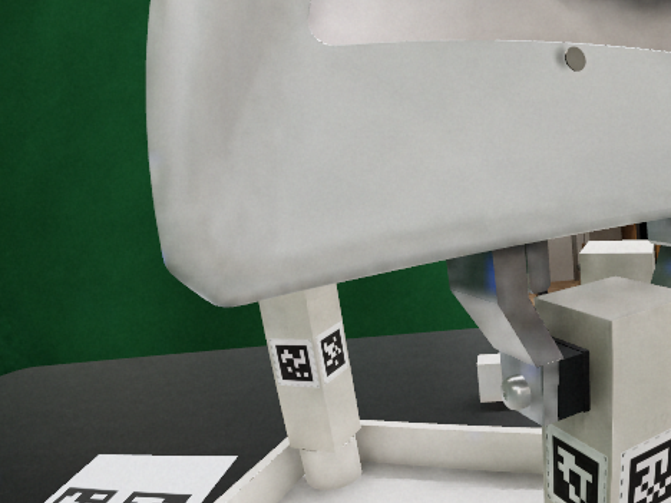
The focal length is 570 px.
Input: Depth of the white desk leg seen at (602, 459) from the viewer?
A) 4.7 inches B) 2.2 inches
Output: A
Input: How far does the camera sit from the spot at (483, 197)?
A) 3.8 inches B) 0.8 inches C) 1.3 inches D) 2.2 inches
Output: A
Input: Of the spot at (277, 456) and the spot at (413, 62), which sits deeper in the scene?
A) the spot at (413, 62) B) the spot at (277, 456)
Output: B
